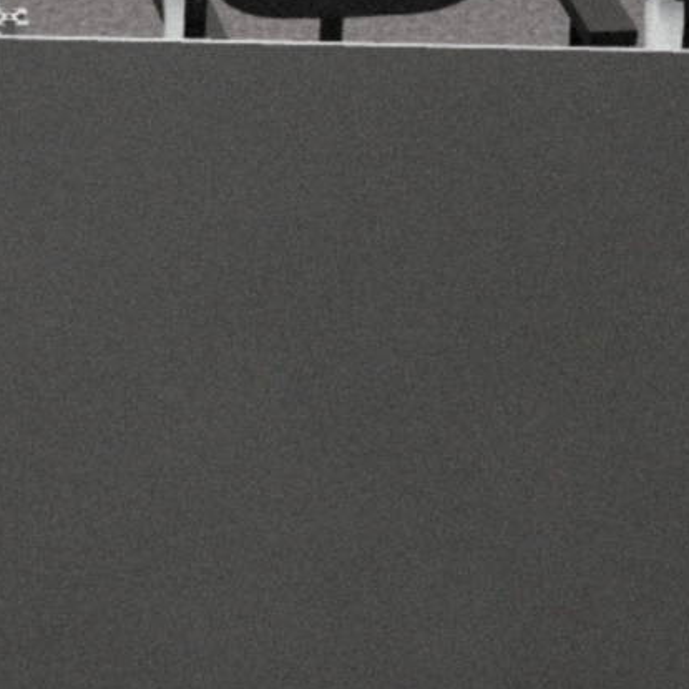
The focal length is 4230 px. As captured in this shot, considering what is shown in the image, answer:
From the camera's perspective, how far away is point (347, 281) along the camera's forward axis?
372.7 cm

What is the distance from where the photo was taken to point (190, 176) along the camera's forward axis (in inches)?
143.91

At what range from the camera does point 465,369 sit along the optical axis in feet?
12.427

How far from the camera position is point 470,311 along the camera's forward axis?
12.325ft

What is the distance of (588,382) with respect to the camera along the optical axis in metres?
3.809

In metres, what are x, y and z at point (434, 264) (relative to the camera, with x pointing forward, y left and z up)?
(3.728, -0.079, 0.070)

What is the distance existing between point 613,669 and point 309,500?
354 mm

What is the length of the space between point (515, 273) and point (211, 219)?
277mm

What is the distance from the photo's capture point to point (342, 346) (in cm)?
376.1

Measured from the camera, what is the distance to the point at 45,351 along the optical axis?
146.88 inches

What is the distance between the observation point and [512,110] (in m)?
3.656

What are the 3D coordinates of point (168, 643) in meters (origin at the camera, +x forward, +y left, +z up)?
(3.908, 0.163, -0.276)

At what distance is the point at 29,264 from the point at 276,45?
11.71 inches

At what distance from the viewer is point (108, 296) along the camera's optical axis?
370.9cm

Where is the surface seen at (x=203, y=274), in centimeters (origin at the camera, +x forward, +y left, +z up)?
(370.8, 12.4, 6.1)
